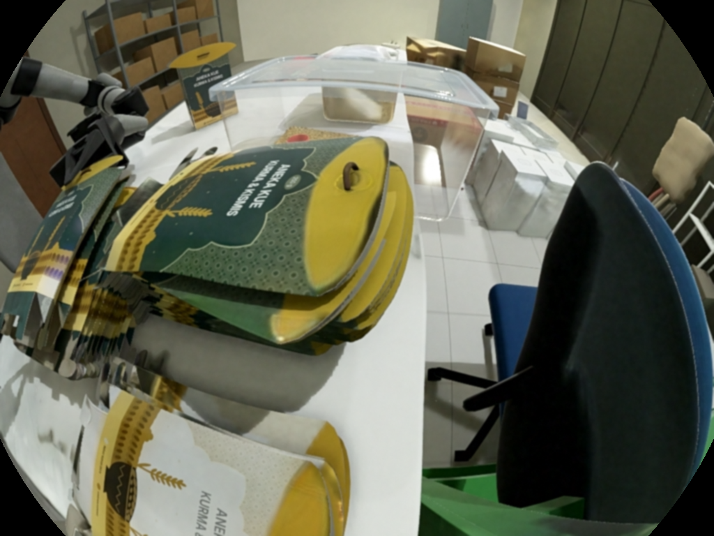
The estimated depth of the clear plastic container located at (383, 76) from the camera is 24.4 centimetres.
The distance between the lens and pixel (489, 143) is 134.4 centimetres.
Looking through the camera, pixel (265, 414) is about 16.8 centimetres away.
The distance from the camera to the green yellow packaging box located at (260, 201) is 14.4 centimetres.
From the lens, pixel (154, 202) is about 16.6 centimetres away.
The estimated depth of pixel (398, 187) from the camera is 18.4 centimetres.
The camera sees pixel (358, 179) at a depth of 15.0 centimetres.
